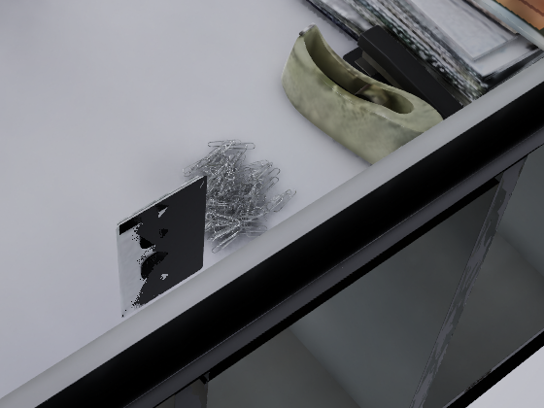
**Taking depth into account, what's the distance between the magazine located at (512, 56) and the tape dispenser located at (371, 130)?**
6.2 inches

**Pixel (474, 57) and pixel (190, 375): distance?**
16.0 inches

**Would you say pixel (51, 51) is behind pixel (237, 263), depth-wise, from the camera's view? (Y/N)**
Y

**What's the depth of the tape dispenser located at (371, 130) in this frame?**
42.8 inches

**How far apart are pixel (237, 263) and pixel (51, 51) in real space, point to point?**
14.9 inches

